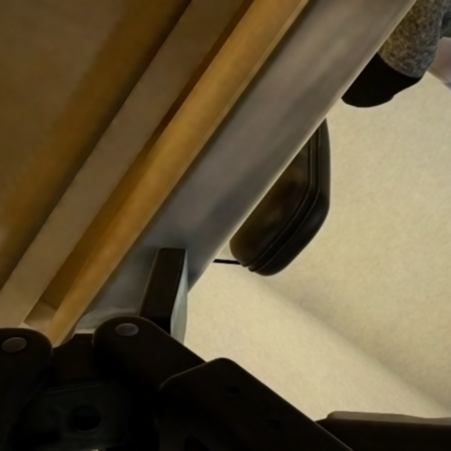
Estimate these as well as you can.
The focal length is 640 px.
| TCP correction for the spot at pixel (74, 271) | Left by 14.3 cm; down by 10.9 cm |
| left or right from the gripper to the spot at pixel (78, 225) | Left |
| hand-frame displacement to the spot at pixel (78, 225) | Left by 11.7 cm; down by 4.9 cm; forward by 15.0 cm |
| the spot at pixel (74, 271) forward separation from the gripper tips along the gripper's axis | 22.1 cm |
